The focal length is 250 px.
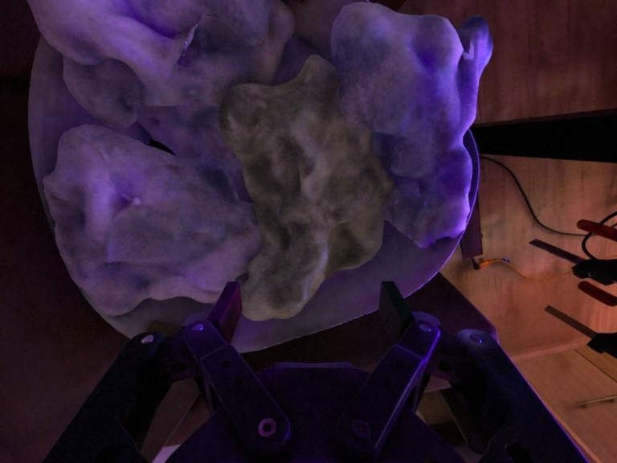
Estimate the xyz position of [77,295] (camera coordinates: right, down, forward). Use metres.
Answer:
(-0.300, 0.083, 0.330)

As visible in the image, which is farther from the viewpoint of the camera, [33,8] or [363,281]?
[363,281]

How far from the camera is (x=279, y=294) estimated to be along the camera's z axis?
0.874 feet

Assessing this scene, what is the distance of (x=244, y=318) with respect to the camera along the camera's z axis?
349 millimetres

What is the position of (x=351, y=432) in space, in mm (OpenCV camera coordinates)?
(12, 54, 68)

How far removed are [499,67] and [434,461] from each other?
1.226 metres

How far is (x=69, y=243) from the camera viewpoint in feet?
0.884

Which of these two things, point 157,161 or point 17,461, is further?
point 17,461

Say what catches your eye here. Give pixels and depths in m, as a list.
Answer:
- cloth (293, 159): 0.254 m

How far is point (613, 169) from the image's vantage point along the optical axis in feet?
3.336

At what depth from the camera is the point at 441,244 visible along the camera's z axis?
25.6 centimetres

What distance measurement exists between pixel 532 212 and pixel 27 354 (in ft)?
4.914

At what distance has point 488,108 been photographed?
938 millimetres

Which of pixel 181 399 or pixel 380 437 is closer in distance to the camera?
pixel 380 437

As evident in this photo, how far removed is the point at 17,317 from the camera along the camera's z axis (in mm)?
282

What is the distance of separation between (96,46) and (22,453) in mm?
429

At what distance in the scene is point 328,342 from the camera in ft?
1.698

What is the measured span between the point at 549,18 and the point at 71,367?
150.6cm
